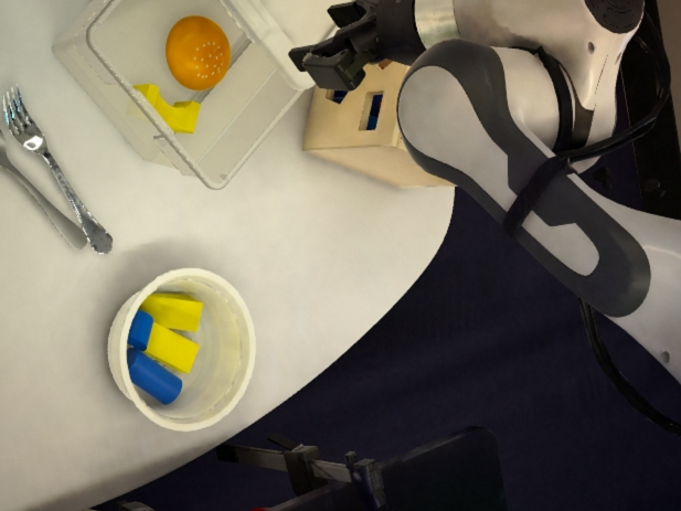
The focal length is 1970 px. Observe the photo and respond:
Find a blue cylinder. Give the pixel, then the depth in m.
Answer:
(145,368), 1.853 m

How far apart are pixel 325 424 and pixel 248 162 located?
3.542ft

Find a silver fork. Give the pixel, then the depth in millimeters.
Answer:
[23, 138], 1802 millimeters

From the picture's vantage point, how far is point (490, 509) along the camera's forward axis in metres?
1.985

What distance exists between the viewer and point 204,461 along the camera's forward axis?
112.13 inches

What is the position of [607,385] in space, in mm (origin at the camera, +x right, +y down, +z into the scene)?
(457, 223, 3370)

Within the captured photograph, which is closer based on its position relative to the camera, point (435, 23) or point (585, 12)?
point (585, 12)

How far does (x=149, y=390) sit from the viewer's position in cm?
186.6

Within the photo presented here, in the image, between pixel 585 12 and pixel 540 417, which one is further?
pixel 540 417

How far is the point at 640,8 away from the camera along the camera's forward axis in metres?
1.472

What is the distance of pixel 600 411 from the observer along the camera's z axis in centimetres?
336.0

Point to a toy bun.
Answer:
[195,36]

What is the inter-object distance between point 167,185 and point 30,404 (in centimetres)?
25.3

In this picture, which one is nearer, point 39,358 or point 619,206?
point 619,206

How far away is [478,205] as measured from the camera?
10.427 feet

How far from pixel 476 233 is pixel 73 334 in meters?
1.418

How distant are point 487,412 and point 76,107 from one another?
1.490m

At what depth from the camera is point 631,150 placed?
340.1 centimetres

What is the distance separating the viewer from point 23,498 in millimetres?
1811

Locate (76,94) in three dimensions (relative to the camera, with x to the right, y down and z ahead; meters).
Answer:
(-0.246, -0.151, 1.841)
